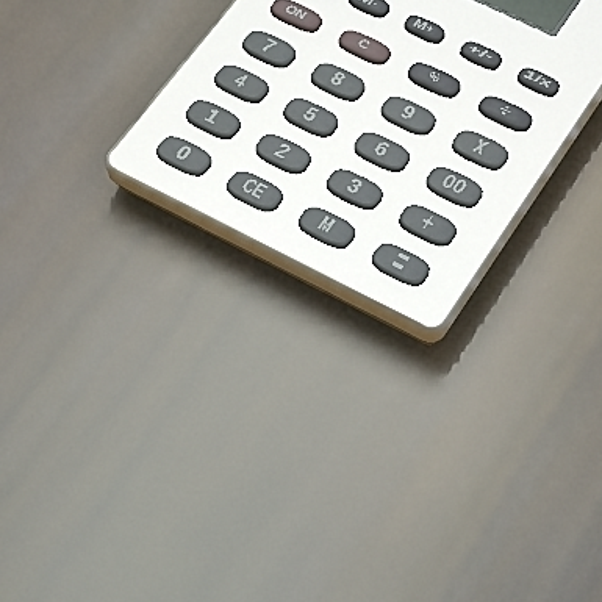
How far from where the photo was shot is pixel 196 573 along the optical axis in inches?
10.62

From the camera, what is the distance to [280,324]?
29.0 cm

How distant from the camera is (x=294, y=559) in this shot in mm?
271

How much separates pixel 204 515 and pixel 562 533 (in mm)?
47

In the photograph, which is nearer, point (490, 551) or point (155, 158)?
point (490, 551)

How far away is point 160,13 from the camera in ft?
1.05

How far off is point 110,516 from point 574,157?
0.09m

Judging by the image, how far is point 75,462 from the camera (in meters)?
0.28

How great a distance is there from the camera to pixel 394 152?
0.29m

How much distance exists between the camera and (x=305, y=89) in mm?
302

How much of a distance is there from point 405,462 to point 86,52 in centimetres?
8.4

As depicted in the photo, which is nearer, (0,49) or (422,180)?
(422,180)

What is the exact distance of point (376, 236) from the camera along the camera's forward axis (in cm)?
28.8

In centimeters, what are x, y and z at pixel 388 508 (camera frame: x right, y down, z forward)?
(1.2, 2.7, 27.5)

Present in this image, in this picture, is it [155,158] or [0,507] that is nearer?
[0,507]

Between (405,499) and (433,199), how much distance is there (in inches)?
1.73

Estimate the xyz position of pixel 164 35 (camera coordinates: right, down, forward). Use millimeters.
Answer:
(-21, -41, 317)
